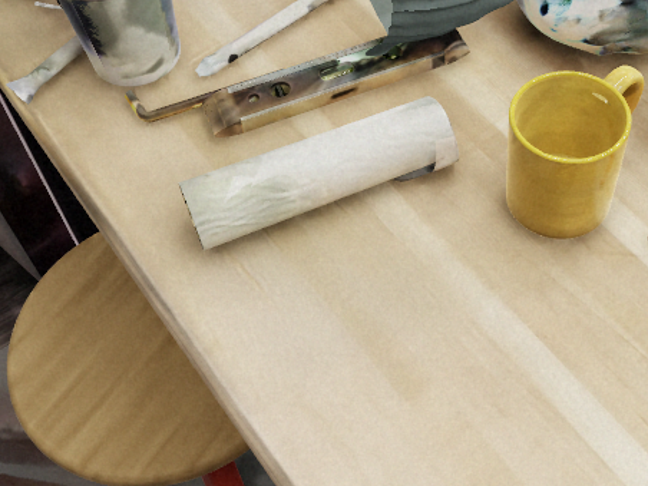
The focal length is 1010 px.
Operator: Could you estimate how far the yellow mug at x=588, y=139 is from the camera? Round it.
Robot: Around 79 cm
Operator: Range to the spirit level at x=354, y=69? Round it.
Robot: Around 87 cm
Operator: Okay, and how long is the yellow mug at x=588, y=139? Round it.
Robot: Around 13 cm
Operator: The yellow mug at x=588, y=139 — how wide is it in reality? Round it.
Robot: Around 8 cm
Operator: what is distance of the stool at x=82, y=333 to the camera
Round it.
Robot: Around 111 cm
